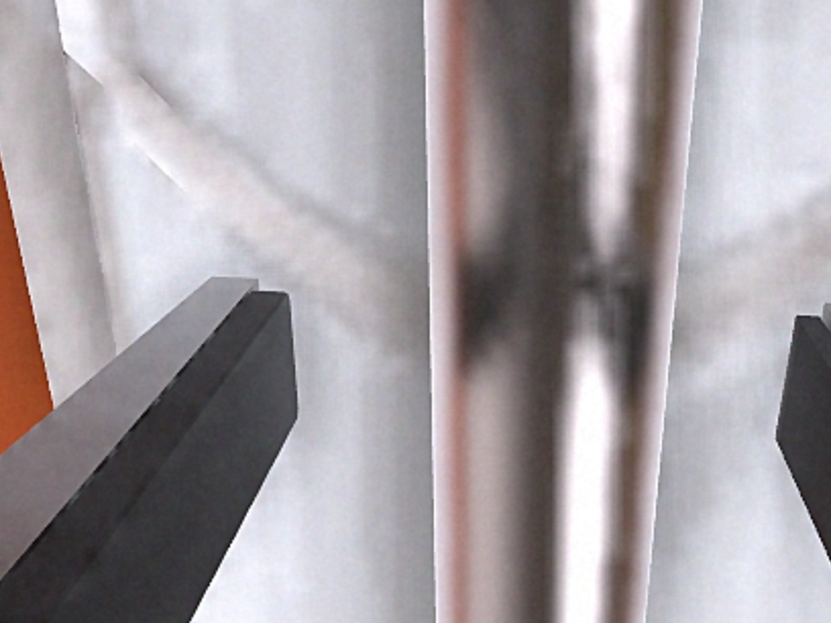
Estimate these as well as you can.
In the direction the gripper is pointing, how far off is the spot at column 131, row 202?
Answer: About 1.5 cm
pointing line of jaws within 3 cm of the spot at column 131, row 202
(Y/N)
Answer: N
